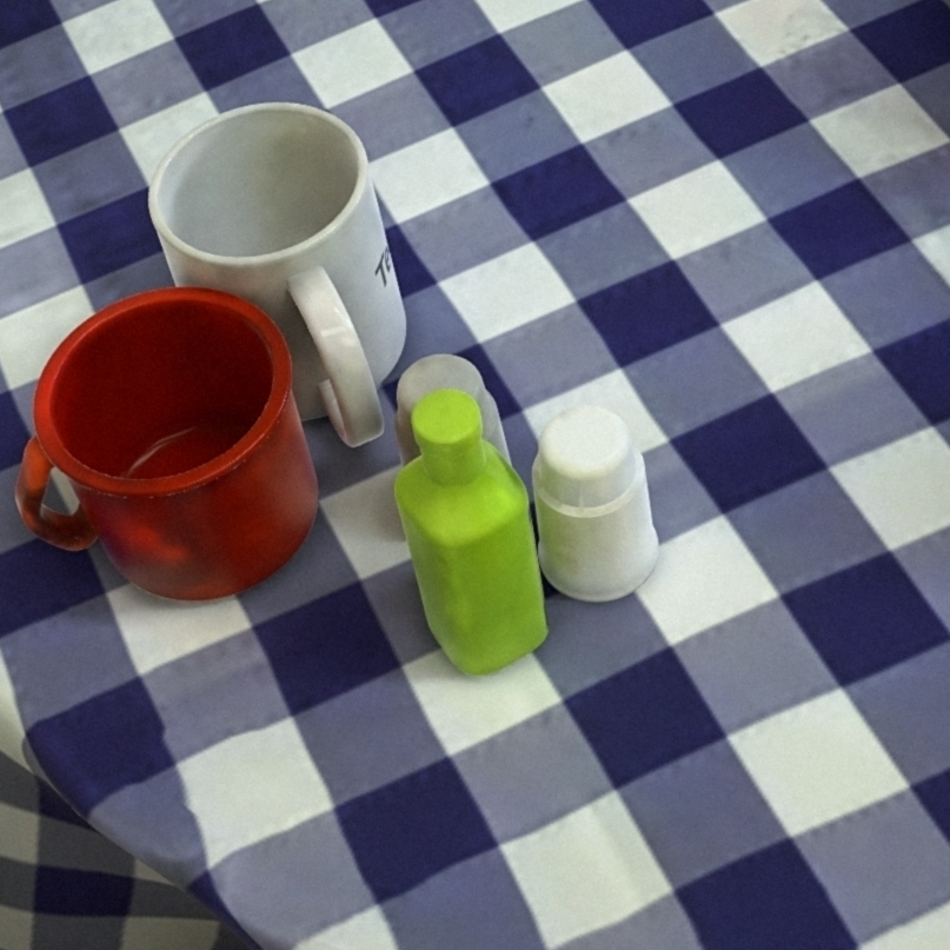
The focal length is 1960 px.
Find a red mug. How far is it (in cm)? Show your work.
Position in the image: (199, 433)
Edges: (147, 591), (209, 288)
Apparent size = sqrt((209 - 147)**2 + (591 - 288)**2) = 309 px
Actual size ~ 11.4 cm
Depth = focal length * actual size / apparent size = 1960 * 11.4 / 309 = 72.3 cm
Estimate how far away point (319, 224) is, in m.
0.798
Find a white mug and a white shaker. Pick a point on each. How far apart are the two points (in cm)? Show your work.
White mug: at (310, 256), depth ~ 70.6 cm
White shaker: at (586, 467), depth ~ 65.6 cm
Offset in the image plane ~ 12.1 cm
Depth offset = 70.6 - 65.6 = 5.0 cm
Distance = sqrt(offset in the image plane**2 + depth offset**2) = sqrt(12.1**2 + 5.0**2) = 13.1 cm
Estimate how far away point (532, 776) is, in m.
0.668
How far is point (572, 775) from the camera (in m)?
0.666
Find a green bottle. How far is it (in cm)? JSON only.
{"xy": [434, 498], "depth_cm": 63.2}
